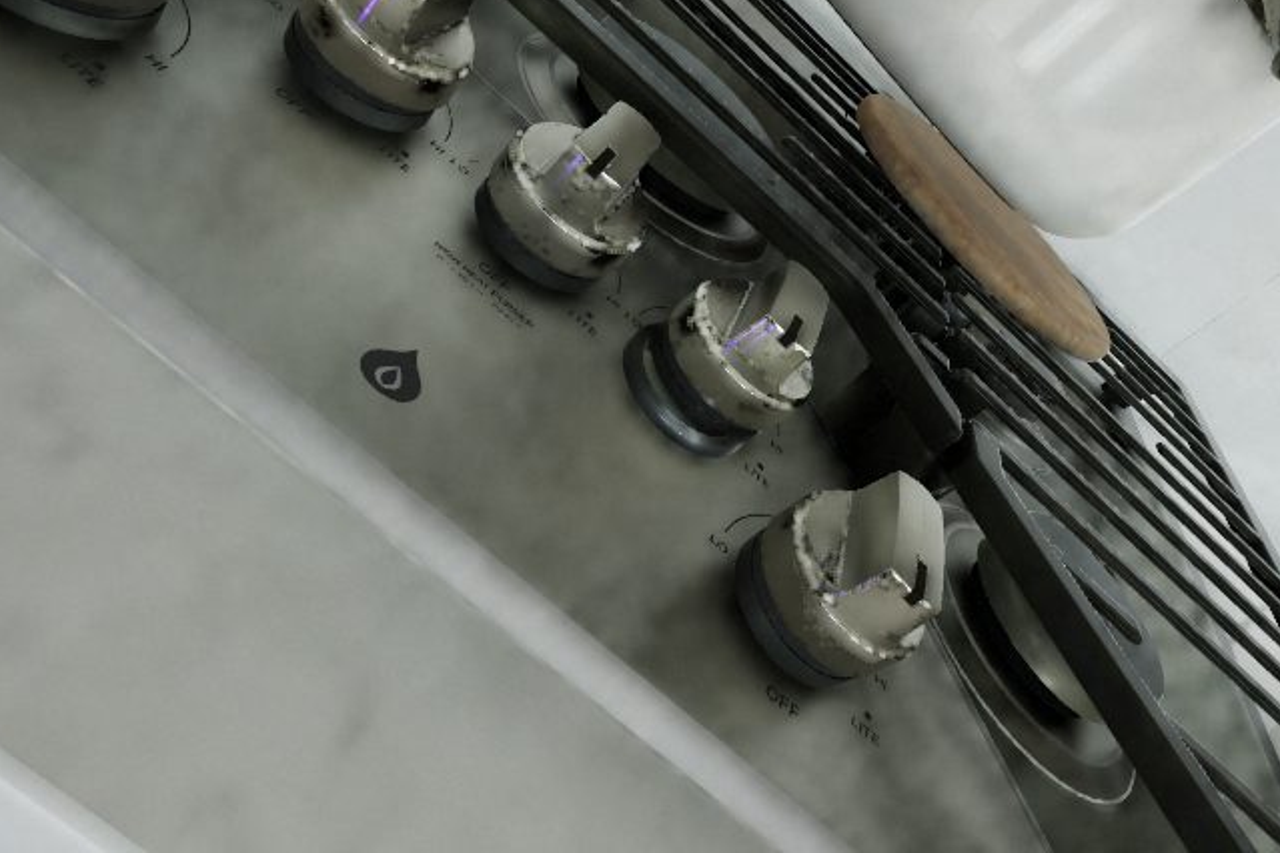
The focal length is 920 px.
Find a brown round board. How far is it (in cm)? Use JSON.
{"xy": [1044, 293], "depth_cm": 44.5}
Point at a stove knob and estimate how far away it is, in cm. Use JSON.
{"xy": [393, 27], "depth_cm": 21.4}
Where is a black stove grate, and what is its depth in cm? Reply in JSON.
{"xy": [894, 369], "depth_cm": 29.0}
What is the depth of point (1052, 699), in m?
0.334
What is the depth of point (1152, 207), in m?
0.327
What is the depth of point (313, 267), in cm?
19.2
